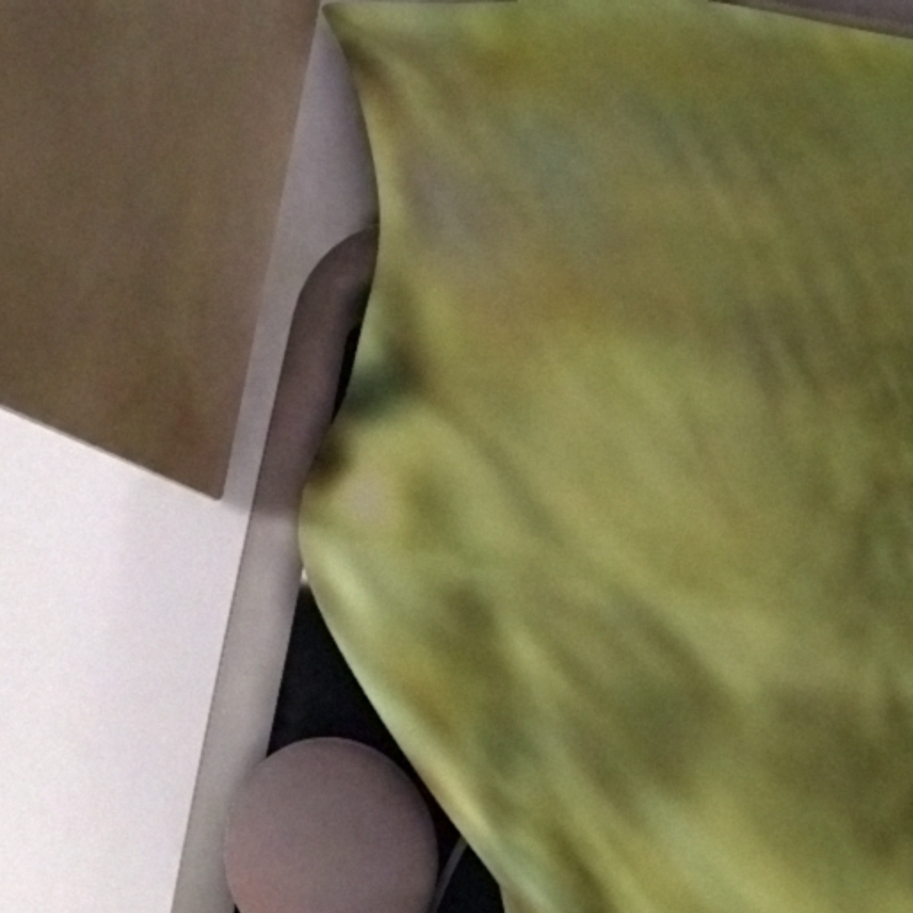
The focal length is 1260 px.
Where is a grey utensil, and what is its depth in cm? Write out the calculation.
Pixel: (345, 839)
Opposite edges: (227, 880), (436, 880)
Size in the image = 436 - 227 = 209 px
Actual size ≈ 2.4 cm
Distance = focal length · actual size / size in the image = 1260 · 2.4 / 209 = 14.5 cm
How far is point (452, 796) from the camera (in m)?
0.143
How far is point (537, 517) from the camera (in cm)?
14.3
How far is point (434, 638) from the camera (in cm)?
14.5
